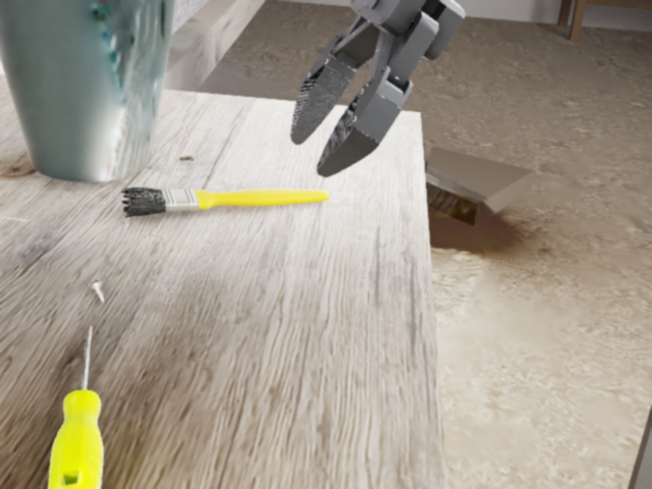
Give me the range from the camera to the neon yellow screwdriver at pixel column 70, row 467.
38.9 cm
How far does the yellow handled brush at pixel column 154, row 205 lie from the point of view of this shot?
67.8 cm
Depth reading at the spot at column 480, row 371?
188.9 cm
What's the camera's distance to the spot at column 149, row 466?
42.7 cm
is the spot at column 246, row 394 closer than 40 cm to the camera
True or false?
false
